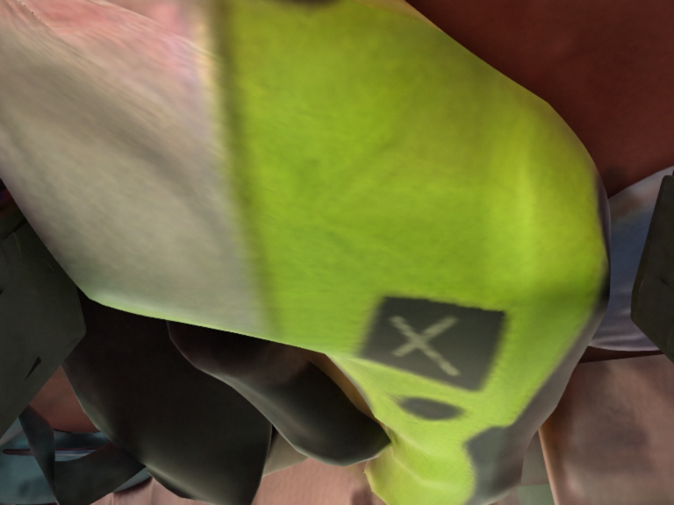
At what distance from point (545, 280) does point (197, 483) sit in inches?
4.50

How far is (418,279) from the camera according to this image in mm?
64

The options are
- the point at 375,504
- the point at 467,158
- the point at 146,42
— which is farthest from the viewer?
the point at 375,504

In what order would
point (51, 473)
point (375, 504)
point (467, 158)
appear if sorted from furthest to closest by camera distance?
point (375, 504) > point (51, 473) > point (467, 158)

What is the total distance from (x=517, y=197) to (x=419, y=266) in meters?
0.016

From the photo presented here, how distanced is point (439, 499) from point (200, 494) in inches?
2.85

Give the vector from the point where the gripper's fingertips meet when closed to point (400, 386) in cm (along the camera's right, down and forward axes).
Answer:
(0.8, 2.3, 1.2)

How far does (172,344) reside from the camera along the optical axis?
0.358 ft

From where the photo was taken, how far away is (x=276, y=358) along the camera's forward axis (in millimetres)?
100

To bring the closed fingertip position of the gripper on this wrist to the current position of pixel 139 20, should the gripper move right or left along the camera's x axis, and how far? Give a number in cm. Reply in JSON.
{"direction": "left", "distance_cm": 1.9}

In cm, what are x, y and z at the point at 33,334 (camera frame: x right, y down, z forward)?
(-4.1, 1.1, 6.9)

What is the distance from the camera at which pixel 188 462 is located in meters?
0.131

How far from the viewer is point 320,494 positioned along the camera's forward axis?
0.208 m

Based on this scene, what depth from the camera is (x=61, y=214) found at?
0.179ft

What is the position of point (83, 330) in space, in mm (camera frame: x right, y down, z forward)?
(-40, 13, 82)

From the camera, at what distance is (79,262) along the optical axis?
0.200 feet

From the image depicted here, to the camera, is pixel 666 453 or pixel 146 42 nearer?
pixel 146 42

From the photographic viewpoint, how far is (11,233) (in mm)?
64

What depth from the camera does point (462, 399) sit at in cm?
9.4

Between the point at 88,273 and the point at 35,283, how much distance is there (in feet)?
0.041

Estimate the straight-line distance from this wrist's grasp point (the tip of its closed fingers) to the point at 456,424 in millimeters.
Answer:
49

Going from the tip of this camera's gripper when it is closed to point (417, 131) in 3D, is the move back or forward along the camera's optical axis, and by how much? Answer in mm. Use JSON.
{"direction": "back", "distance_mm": 19}

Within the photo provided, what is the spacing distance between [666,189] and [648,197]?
0.087 feet

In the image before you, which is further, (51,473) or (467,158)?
(51,473)

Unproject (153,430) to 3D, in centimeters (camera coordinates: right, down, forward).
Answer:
(-4.3, 4.2, 12.0)

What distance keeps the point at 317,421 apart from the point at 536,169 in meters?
0.077

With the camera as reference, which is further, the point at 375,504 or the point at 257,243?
the point at 375,504
